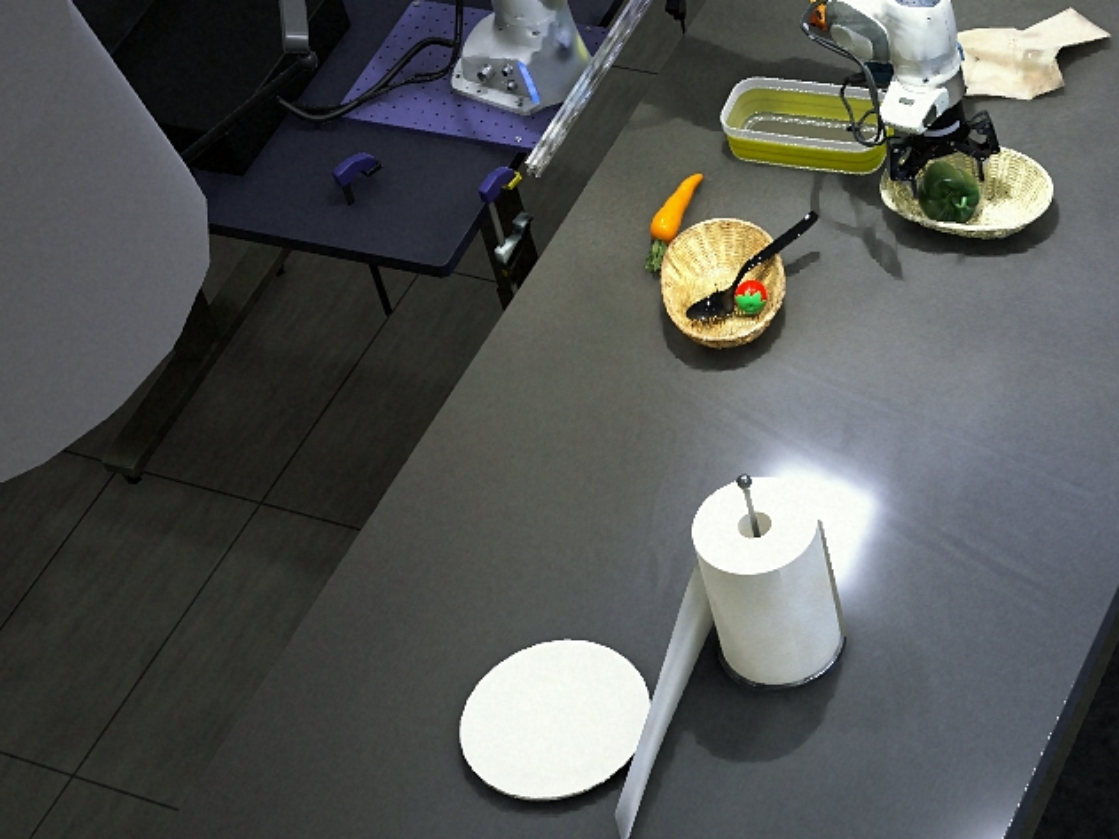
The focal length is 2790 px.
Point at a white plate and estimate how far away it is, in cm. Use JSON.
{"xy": [575, 740], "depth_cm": 328.6}
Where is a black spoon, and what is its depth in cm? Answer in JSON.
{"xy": [712, 309], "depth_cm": 372.9}
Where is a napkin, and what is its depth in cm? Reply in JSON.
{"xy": [1022, 77], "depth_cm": 394.1}
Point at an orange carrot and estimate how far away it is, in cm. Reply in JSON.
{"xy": [662, 220], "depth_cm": 382.4}
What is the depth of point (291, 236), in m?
4.124
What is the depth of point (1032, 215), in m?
3.687
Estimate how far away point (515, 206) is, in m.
4.447
